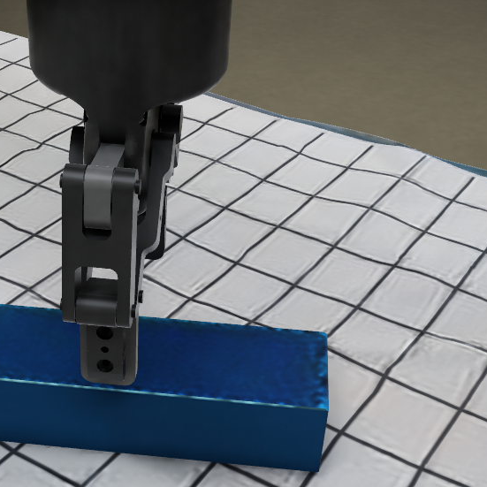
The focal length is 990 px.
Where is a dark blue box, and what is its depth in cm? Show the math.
Location: (16, 365)
Endpoints: (138, 454), (150, 317)
Span in the image = √((150 - 138)² + (454 - 317)²) = 138 px
Actual span ≈ 6.4 cm
Distance = focal length · actual span / span in the image = 990 · 6.4 / 138 = 45.9 cm
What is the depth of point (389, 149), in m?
0.685
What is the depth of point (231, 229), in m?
0.598
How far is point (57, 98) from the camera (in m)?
0.758
